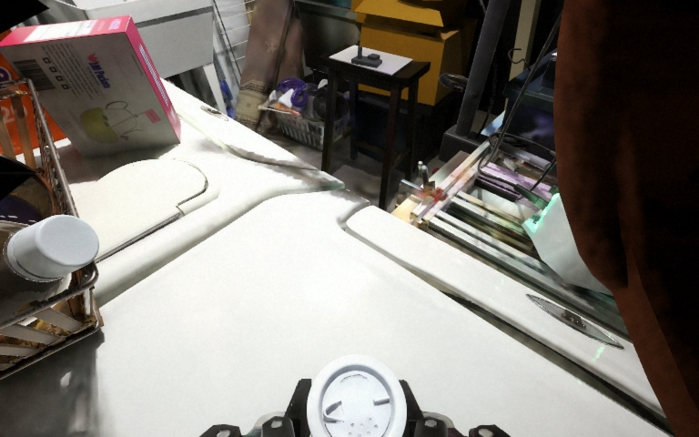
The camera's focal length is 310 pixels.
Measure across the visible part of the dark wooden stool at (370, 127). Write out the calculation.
True span ≈ 46.9 cm
Opposite edges: (324, 120), (414, 135)
Apparent span = √((414 − 324)² + (135 − 120)²) = 91 px
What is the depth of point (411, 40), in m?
1.48
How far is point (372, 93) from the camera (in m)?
1.81
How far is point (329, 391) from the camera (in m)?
0.13
